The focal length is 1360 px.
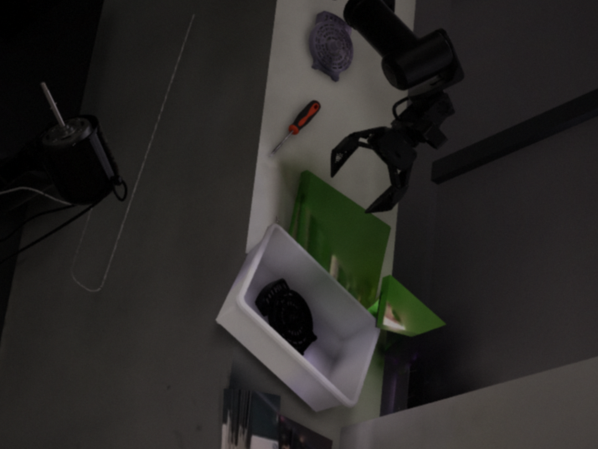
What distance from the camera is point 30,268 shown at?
3.263 meters

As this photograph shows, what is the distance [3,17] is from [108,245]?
0.562 metres

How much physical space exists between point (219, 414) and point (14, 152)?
91.6 centimetres

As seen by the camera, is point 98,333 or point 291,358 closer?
point 291,358

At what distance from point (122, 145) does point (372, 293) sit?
2.475 ft

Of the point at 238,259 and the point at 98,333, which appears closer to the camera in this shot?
the point at 238,259

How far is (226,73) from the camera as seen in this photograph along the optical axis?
9.535ft

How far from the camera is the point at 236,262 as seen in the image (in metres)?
2.604

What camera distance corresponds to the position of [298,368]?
97.07 inches

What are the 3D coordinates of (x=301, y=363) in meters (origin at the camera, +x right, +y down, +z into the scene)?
(0.004, 0.248, 2.437)

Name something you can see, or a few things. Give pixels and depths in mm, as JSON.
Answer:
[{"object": "black stand fan", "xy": [61, 156], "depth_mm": 2147}, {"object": "white plastic tub", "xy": [353, 329], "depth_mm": 2655}, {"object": "black fan motor cover", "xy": [292, 318], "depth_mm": 2563}]

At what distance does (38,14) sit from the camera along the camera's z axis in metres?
3.022

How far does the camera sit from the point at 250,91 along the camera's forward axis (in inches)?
110.37

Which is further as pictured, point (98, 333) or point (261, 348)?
point (98, 333)

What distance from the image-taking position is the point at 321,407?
2523 mm

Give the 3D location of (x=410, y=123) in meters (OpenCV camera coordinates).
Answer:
(0.206, -0.186, 2.512)

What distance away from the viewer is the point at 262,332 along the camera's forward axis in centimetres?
243.3

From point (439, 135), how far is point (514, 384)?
462 millimetres
